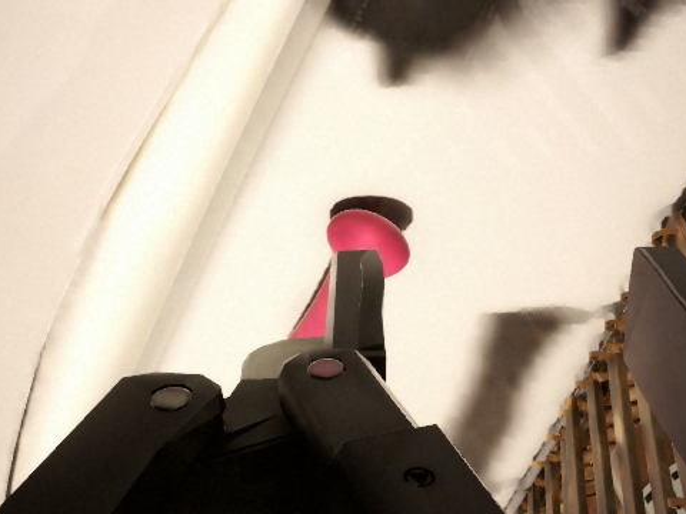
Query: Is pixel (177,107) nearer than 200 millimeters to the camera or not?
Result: No.
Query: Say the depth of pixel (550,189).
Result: About 268 millimeters.
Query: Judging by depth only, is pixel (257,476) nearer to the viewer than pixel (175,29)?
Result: Yes.
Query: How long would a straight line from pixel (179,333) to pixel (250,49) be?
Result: About 85 millimeters.
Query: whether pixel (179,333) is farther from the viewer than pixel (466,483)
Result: Yes.
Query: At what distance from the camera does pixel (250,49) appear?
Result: About 243 millimeters.
